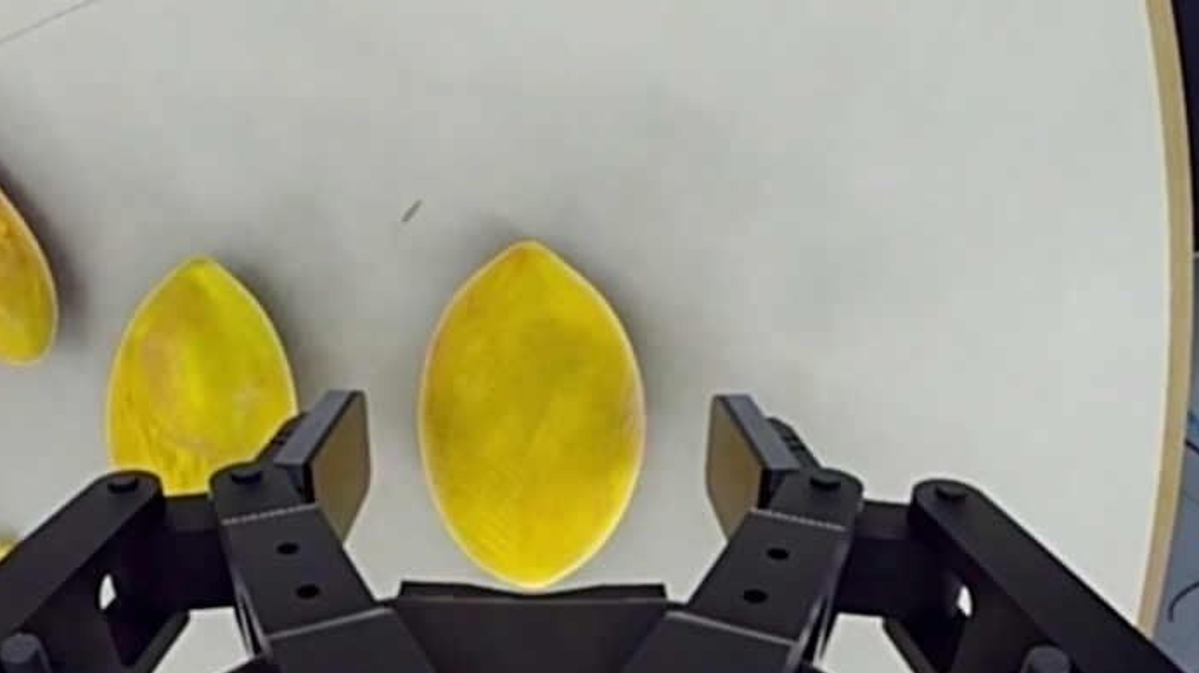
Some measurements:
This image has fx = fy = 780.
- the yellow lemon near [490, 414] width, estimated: 5.5 cm.
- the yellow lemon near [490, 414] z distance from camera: 14.6 cm.
